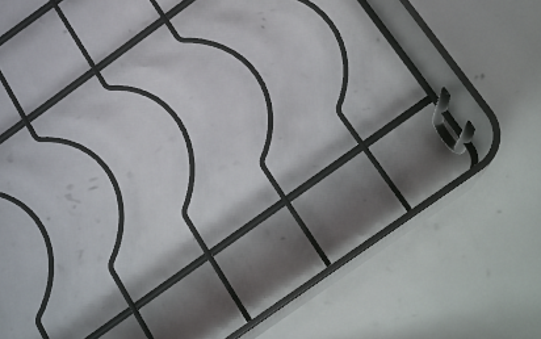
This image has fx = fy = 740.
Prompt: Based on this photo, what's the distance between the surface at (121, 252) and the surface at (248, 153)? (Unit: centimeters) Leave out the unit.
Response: 6.8

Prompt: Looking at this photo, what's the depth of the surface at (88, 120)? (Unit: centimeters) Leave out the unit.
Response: 32.5

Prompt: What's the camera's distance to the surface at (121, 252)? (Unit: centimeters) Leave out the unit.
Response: 31.3

